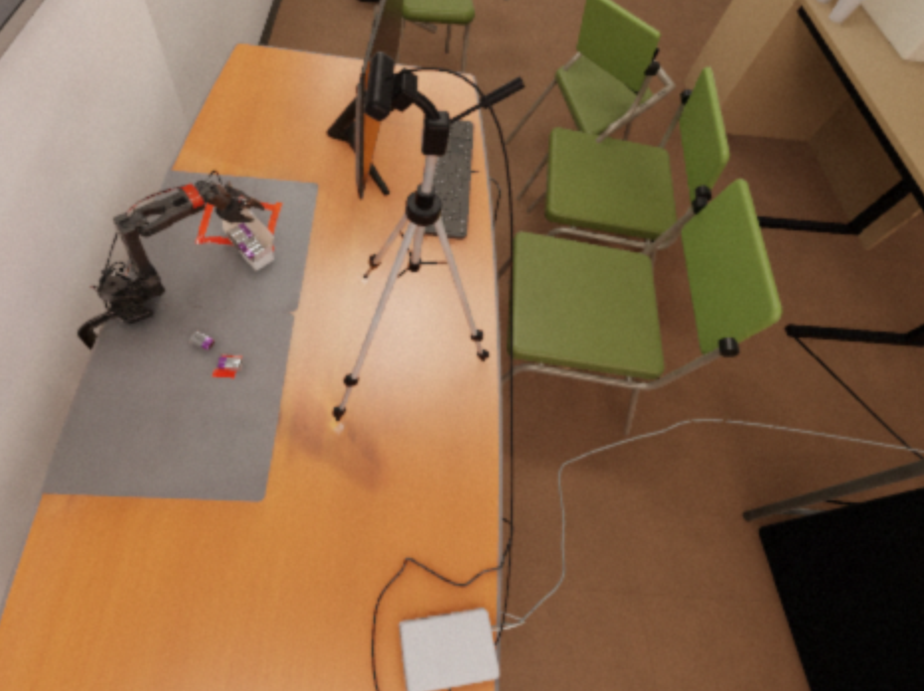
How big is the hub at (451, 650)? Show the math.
Actual span ≈ 15.0 cm
Edges: (403, 658), (494, 643)
Span in pixels = sqrt((494 - 403)^2 + (658 - 643)^2) = 92 px
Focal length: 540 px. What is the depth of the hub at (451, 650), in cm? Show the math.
Distance from the camera = focal length * actual span / span in pixels = 540 * 15.0 / 92 = 88.0 cm
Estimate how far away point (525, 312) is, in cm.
158.9
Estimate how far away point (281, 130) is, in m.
1.529
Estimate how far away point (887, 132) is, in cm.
174.2
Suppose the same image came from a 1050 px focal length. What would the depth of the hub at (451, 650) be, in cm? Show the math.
Distance from the camera = focal length * actual span / span in pixels = 1050 * 15.0 / 92 = 171.2 cm
